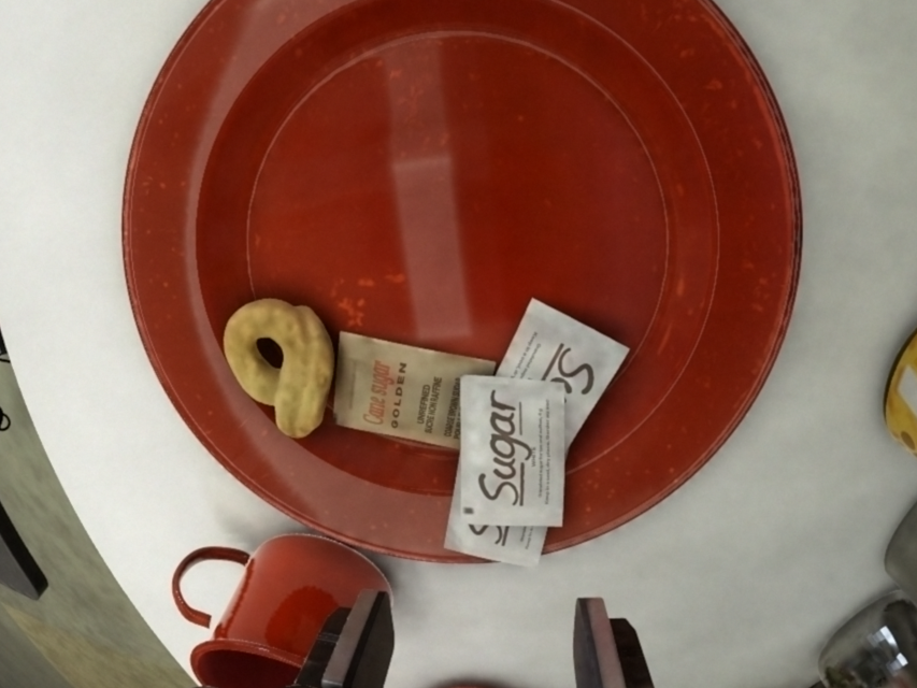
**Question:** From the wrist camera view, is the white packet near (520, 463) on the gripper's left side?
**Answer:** no

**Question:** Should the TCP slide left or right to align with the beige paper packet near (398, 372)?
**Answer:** left

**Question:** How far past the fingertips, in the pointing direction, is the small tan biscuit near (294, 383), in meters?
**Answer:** 0.058 meters

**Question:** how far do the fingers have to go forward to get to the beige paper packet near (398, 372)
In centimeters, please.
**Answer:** 7.8 centimeters

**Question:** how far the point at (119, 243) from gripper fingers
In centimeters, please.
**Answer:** 20.7 centimeters

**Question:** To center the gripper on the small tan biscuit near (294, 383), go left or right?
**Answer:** left

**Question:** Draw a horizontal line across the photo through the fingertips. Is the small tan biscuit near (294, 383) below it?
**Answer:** no

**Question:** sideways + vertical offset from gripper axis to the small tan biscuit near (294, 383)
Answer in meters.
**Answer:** left by 0.069 meters, up by 0.049 meters

